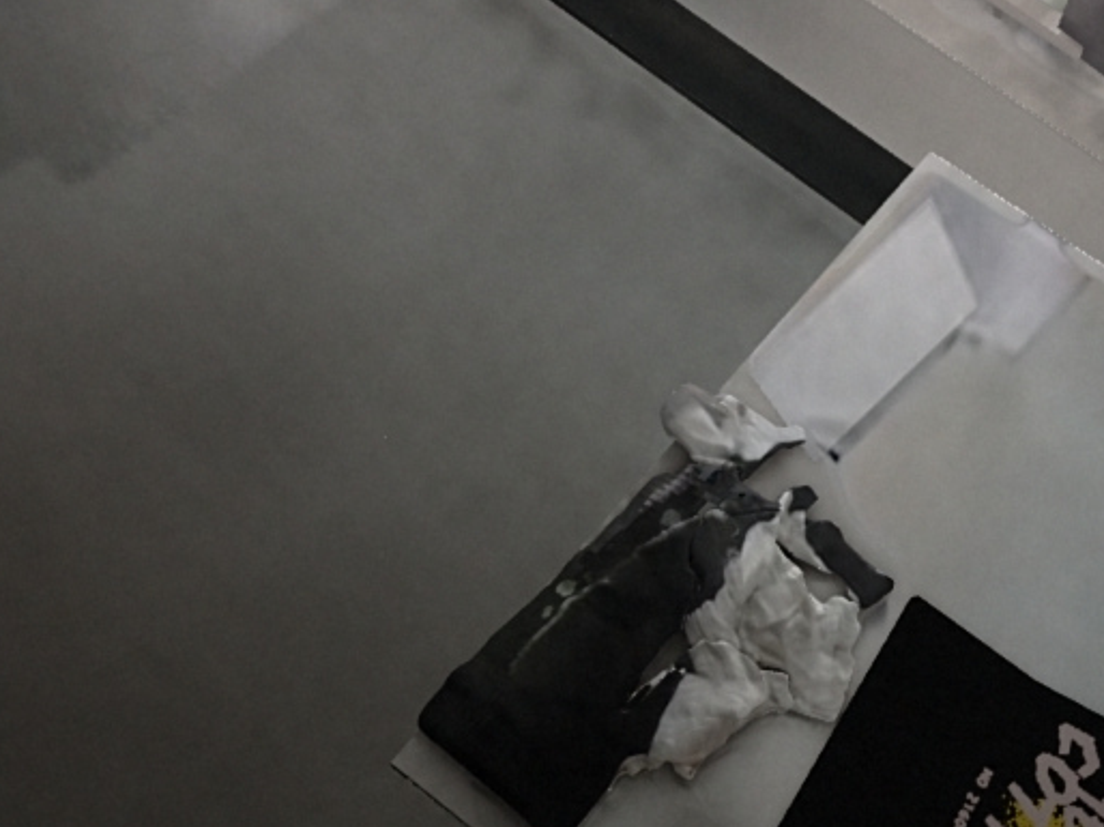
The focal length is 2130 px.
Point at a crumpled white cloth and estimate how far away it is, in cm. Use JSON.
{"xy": [735, 432], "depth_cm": 291.5}
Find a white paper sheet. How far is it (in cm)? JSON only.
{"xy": [825, 389], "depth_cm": 300.6}
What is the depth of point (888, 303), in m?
3.091
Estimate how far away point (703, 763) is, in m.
2.708
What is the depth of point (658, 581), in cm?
277.7
